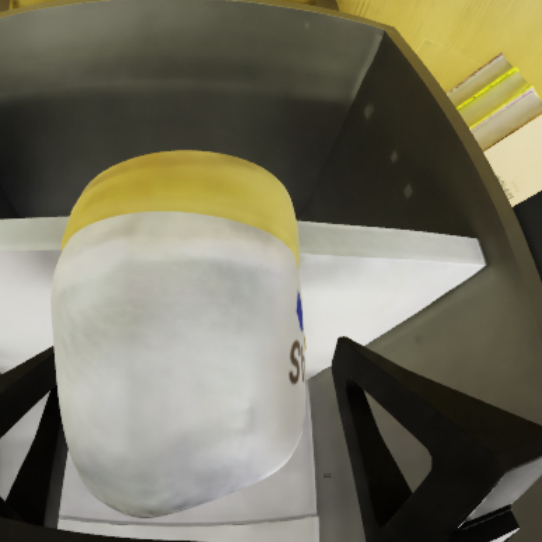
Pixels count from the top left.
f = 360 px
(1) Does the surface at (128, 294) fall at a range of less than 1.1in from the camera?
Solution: no
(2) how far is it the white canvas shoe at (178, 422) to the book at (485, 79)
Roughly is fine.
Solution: about 21in
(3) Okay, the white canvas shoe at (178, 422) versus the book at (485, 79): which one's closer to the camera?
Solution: the white canvas shoe
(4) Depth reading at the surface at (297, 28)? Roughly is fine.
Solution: about 9in
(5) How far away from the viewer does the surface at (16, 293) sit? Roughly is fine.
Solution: about 5in
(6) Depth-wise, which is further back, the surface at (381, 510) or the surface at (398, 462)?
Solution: the surface at (398, 462)
